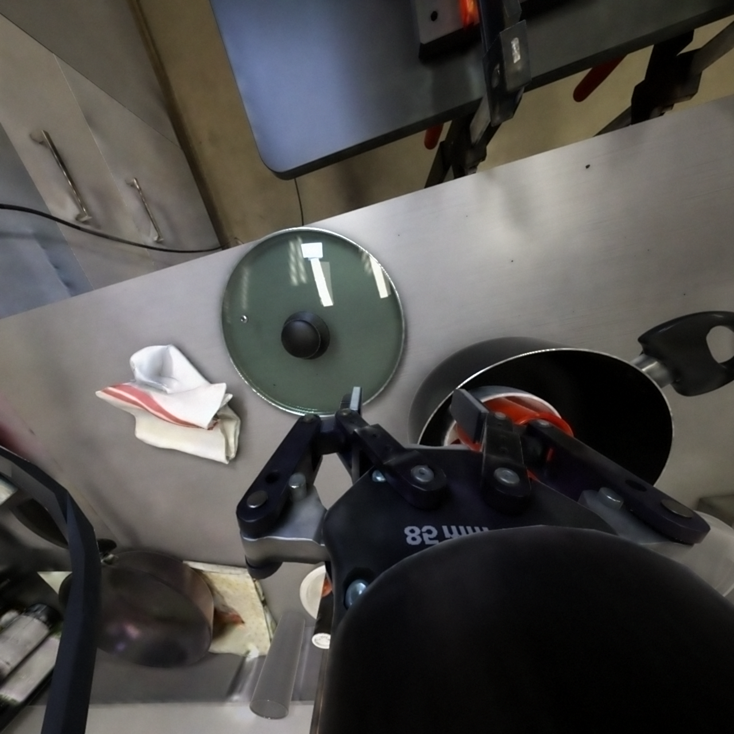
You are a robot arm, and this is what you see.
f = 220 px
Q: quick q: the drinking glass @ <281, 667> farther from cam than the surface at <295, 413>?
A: yes
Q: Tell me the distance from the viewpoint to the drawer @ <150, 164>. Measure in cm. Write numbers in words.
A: seventy-three centimetres
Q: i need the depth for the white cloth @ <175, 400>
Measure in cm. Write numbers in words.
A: twenty-eight centimetres
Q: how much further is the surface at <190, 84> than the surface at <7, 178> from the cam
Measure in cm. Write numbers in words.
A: fifty-one centimetres
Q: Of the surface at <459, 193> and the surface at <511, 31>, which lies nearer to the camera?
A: the surface at <511, 31>
